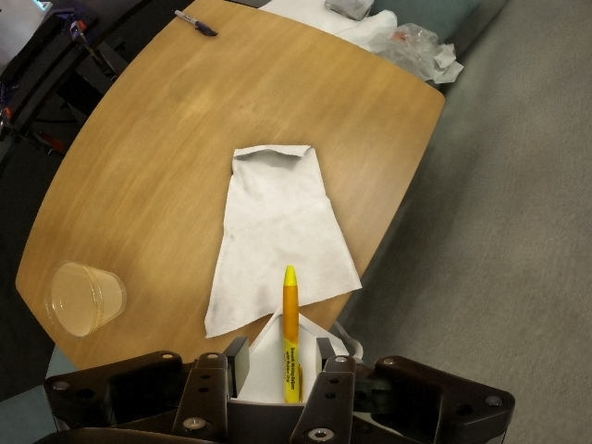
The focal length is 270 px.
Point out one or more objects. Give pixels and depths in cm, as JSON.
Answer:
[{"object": "yellow pen", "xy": [290, 397], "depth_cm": 18.6}, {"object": "clear cup", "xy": [67, 302], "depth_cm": 23.6}, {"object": "white cloth", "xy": [285, 178], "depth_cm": 30.3}]

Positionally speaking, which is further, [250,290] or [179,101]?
[179,101]

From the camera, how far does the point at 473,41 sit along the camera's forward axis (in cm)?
62.1

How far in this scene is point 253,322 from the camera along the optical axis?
0.29 m

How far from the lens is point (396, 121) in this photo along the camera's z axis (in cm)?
32.1

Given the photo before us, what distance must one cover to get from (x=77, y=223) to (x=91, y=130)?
148 millimetres

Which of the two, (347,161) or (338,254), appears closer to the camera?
(338,254)

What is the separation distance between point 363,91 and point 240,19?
0.24 m

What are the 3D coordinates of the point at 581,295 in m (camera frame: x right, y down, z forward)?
(0.183, 0.047, 0.098)

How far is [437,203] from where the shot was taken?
413mm

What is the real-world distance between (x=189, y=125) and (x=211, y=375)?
327 millimetres

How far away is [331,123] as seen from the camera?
320 millimetres

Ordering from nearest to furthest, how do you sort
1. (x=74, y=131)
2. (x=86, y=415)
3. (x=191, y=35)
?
(x=86, y=415) < (x=191, y=35) < (x=74, y=131)

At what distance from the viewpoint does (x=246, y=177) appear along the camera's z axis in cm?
30.4

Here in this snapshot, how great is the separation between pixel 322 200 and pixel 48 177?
165.0 cm

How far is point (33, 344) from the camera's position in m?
0.94

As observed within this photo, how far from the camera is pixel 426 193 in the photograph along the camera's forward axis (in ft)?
1.58

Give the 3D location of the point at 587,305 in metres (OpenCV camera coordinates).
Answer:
(0.180, 0.052, 0.089)
